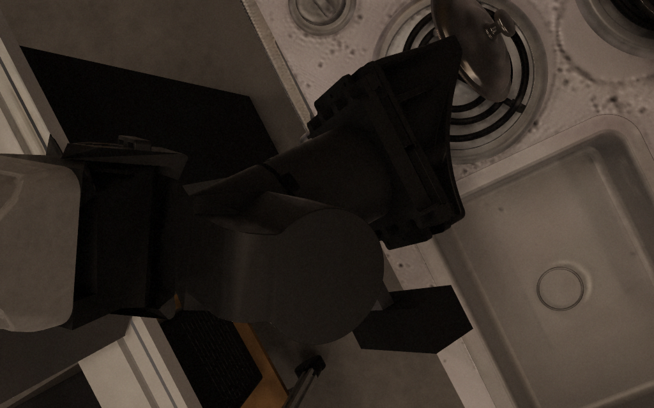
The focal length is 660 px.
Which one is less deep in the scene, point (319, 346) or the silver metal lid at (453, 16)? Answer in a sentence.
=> Of point (319, 346) and the silver metal lid at (453, 16), the lower depth value goes to the silver metal lid at (453, 16).
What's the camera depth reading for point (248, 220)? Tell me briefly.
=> Point (248, 220) is at a depth of 10.9 inches.
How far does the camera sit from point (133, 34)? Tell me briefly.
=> The camera is separated from point (133, 34) by 47.0 inches.
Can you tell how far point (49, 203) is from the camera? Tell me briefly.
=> Point (49, 203) is at a depth of 9.8 inches.
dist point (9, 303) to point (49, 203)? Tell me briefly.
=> The Euclidean distance from point (9, 303) to point (49, 203) measures 1.5 inches.
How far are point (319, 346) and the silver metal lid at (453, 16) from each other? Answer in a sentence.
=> The Euclidean distance from point (319, 346) to the silver metal lid at (453, 16) measures 33.9 inches.
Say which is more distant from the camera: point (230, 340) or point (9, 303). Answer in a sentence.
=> Comparing point (230, 340) with point (9, 303), the object at greater depth is point (230, 340).
